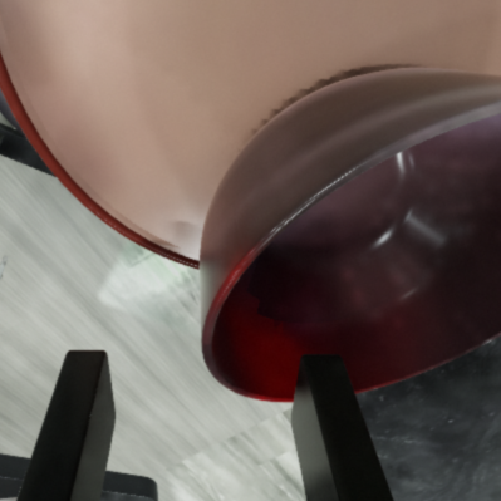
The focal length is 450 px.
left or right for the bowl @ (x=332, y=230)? right
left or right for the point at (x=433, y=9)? right
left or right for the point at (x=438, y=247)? right
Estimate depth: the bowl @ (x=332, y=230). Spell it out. sixteen centimetres
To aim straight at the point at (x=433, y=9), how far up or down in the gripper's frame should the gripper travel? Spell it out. up six centimetres
